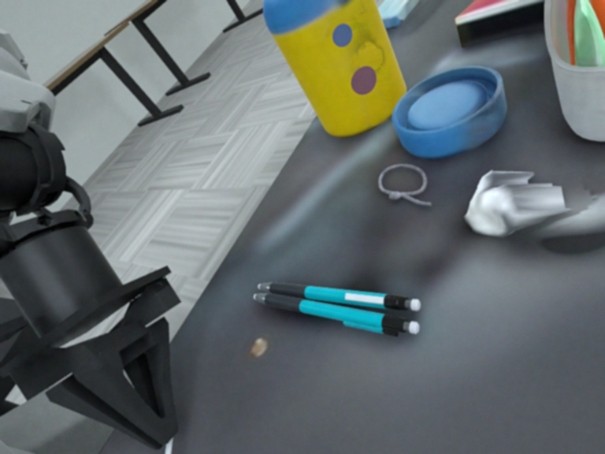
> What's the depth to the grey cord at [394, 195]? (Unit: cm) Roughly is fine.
Approx. 31 centimetres
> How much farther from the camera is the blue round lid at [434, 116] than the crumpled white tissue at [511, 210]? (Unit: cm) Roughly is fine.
Approx. 9 centimetres
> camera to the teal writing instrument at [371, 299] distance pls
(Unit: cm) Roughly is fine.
Approx. 25 centimetres
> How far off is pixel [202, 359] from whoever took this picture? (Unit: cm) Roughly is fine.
Approx. 31 centimetres
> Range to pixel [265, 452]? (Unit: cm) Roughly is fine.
Approx. 23 centimetres
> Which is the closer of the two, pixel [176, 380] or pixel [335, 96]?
Pixel [176, 380]
